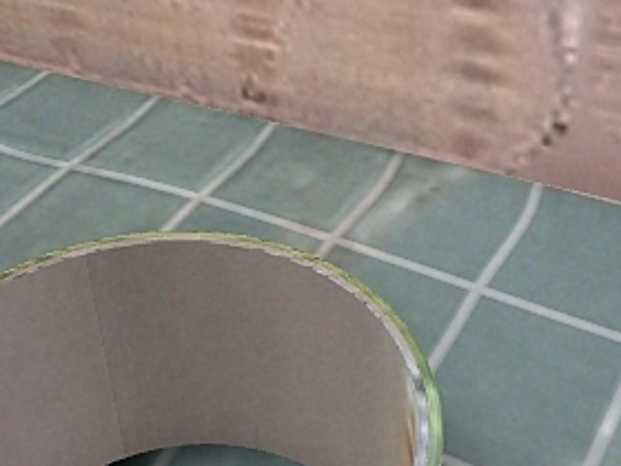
depth reading for the surface at (x=395, y=147)	31 centimeters
depth reading for the surface at (x=156, y=378)	21 centimeters
depth reading for the surface at (x=174, y=349)	20 centimeters
